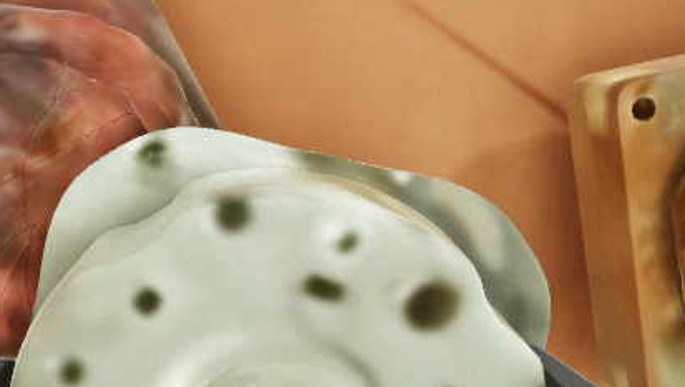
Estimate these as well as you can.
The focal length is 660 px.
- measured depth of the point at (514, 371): 9.4 centimeters
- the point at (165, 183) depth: 10.5 centimeters
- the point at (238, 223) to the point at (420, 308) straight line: 2.7 centimeters
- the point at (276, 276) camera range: 8.7 centimeters
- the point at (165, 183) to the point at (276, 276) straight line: 2.9 centimeters
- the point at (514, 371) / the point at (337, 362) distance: 2.4 centimeters
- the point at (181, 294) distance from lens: 8.6 centimeters
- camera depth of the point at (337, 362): 9.0 centimeters
